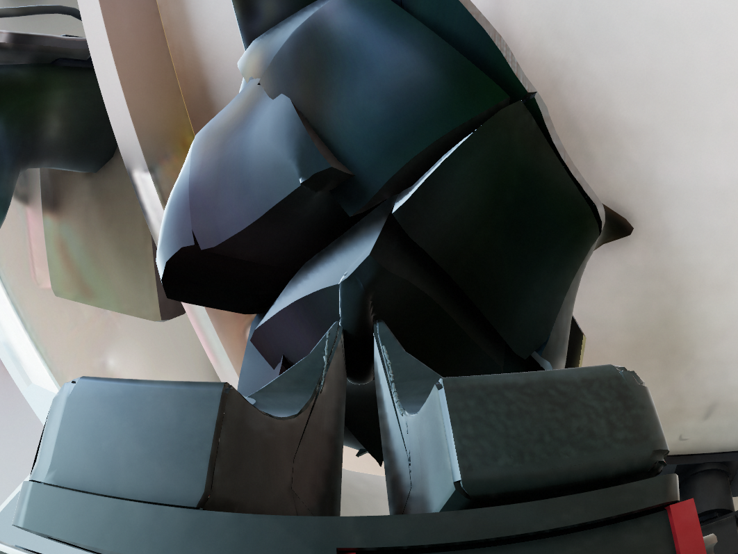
Question: From this vantage point, how far off is the spot at (729, 493)?
A) 20 cm
B) 31 cm
Answer: B)

Question: Please determine how far apart the spot at (733, 183) and the spot at (424, 244) are.
A) 6 cm
B) 16 cm
C) 27 cm
D) 10 cm
Answer: C)

Question: Camera-to-spot at (445, 267) range?
A) 16 cm
B) 9 cm
Answer: A)

Question: How far does the spot at (335, 39) lie from the point of view of this shot?
A) 9 cm
B) 3 cm
C) 17 cm
D) 5 cm
Answer: C)

Question: How far does the spot at (558, 127) lie from the point of view of this shot?
A) 47 cm
B) 28 cm
Answer: B)

Question: Estimate how far from the lens the spot at (733, 183) is.
A) 25 cm
B) 13 cm
Answer: A)

Question: What's the distance between the spot at (81, 172) and the spot at (335, 39)?
A) 51 cm
B) 106 cm
C) 35 cm
D) 73 cm
Answer: D)

Question: The spot at (81, 172) and the spot at (424, 244): which is further from the camera?
A) the spot at (424, 244)
B) the spot at (81, 172)
Answer: B)

